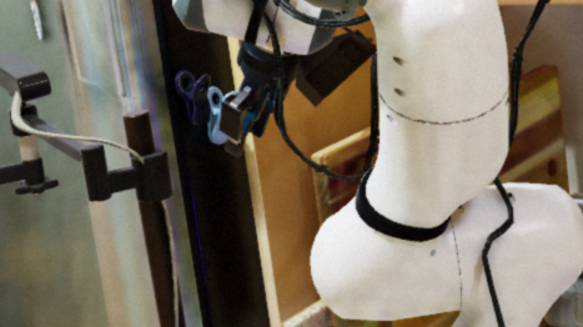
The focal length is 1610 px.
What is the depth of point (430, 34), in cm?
129.1
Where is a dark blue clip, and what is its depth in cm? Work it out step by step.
Location: (195, 110)
Edge pixels: (192, 74), (192, 123)
Span in pixels = 123 - 74 = 49 px
Real span ≈ 6.1 cm
Distance = focal length · real span / span in pixels = 1610 · 6.1 / 49 = 200.4 cm
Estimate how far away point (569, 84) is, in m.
2.49
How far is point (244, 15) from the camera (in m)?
1.70
